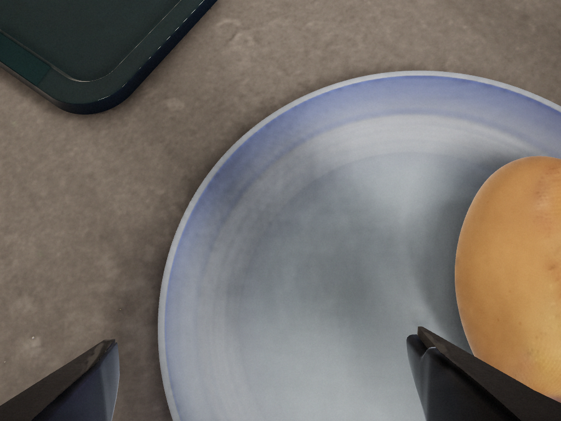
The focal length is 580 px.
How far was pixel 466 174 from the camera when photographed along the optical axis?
0.248 m

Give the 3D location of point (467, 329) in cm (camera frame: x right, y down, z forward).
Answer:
(6.2, 3.9, 19.4)

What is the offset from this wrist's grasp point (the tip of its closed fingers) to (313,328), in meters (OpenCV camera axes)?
(0.016, 0.013, 0.094)

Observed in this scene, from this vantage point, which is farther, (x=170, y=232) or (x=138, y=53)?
(x=138, y=53)

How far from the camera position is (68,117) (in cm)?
27.5

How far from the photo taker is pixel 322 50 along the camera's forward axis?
28.0 centimetres

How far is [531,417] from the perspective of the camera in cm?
9.2

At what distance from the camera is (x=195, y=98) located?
0.275 metres

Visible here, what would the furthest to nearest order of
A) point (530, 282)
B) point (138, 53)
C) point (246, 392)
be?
point (138, 53)
point (246, 392)
point (530, 282)

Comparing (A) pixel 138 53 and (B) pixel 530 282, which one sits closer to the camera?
(B) pixel 530 282

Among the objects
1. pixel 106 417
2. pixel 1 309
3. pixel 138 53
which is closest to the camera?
pixel 106 417

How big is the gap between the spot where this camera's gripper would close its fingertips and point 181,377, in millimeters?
86

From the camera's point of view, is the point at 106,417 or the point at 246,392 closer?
the point at 106,417

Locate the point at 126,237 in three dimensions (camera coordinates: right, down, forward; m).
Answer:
(-0.067, 0.012, 0.252)

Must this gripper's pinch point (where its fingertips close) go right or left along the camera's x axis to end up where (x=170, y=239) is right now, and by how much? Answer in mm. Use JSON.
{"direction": "left", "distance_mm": 44}

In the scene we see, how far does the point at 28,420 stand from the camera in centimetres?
9.2

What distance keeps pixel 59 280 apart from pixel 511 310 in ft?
0.585

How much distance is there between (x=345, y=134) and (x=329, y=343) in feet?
0.292

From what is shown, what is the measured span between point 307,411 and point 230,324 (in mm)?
44

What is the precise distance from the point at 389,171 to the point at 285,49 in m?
0.082

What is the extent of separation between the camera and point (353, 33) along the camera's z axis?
0.282 meters

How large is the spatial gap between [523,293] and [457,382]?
76mm

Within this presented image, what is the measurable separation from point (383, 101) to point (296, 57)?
0.054 metres

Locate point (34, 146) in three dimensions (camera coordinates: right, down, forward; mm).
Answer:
(-114, -30, 271)

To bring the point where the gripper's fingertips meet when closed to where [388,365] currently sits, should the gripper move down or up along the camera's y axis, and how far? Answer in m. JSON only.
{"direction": "down", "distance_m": 0.026}

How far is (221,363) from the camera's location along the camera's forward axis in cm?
22.4

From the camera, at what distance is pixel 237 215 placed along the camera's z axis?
9.53 inches
